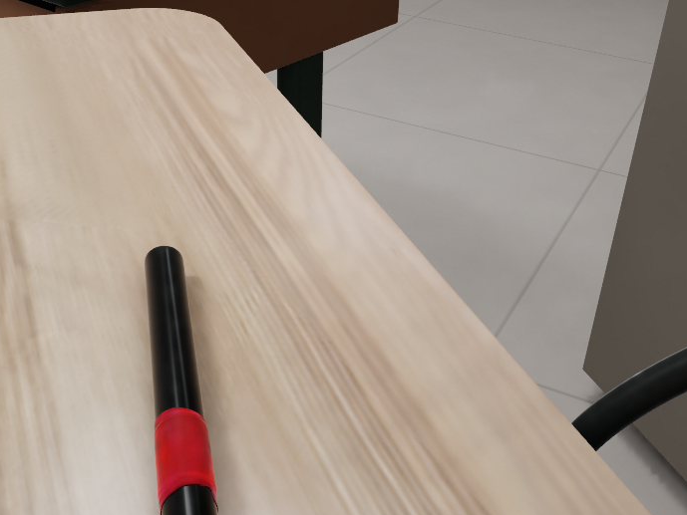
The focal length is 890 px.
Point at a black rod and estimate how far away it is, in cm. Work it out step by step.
Location: (195, 504)
Edges: (154, 413), (203, 408)
Apparent span = √((203 − 154)² + (413 − 408)²) = 49 px
Physical span ≈ 1.1 cm
Distance = focal length × physical span / apparent span = 890 × 1.1 / 49 = 20.0 cm
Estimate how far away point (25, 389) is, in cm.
22.6
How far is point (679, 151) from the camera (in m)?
1.054
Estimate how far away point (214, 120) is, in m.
0.370
